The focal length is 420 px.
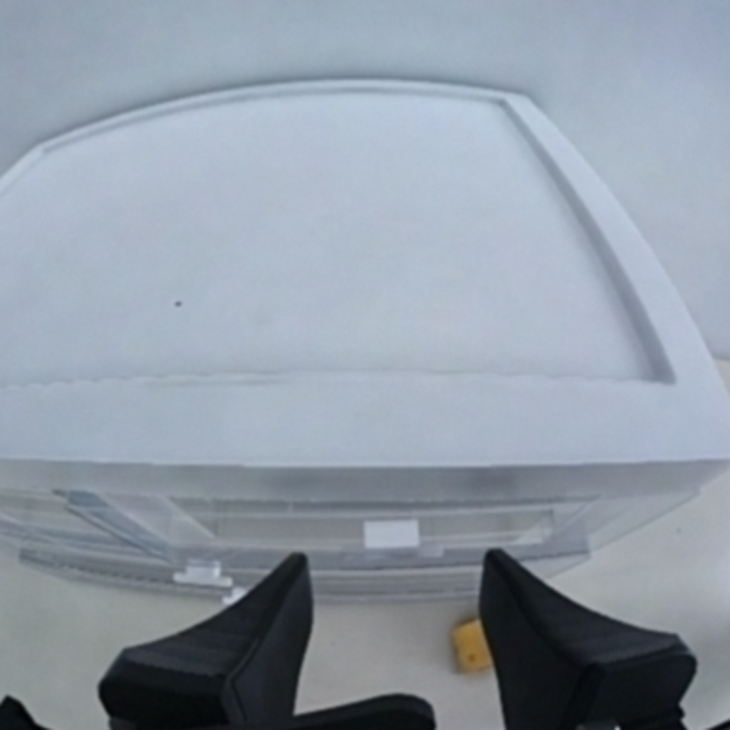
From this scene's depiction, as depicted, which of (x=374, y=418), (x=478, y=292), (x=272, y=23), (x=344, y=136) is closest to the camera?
(x=374, y=418)

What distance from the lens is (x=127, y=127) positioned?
20.8cm

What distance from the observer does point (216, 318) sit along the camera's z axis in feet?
0.314

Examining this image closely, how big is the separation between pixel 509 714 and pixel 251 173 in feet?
0.604

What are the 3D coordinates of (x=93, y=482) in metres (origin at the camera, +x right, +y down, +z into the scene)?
(-0.062, 0.024, 0.079)

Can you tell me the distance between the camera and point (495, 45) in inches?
7.68

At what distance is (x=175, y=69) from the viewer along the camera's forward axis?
0.207 m

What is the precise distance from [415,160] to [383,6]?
13.6cm

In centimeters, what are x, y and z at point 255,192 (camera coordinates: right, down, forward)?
(-3.8, -6.0, 13.3)

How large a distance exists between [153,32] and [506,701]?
1.161 ft

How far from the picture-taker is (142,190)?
14.4cm

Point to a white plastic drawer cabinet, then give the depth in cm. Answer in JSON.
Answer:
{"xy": [465, 357], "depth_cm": 8.7}

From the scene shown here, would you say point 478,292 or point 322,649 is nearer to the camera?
point 478,292

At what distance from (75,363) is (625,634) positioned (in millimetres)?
135

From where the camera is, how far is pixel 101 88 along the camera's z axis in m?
0.207

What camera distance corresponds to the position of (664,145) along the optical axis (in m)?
0.222

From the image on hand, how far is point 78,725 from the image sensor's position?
18.2cm
